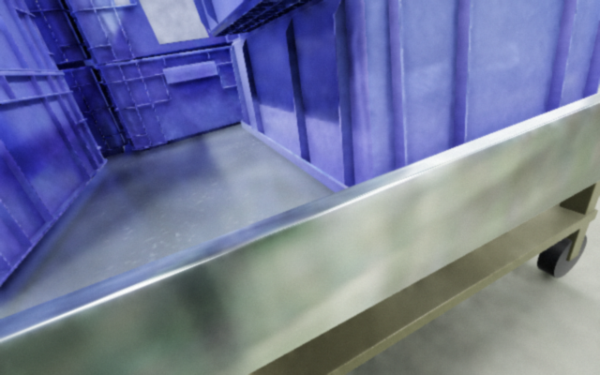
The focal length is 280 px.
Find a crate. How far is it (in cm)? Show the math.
Location: (141, 94)
Edges: (163, 55), (177, 141)
Size in pixels = √((177 − 163)² + (141 − 55)²) = 87 px
Real size ≈ 16.9 cm
Distance from the camera = focal length × real size / size in pixels = 280 × 16.9 / 87 = 54.4 cm
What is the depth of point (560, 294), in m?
0.66
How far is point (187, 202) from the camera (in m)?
0.33
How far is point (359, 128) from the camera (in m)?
0.23
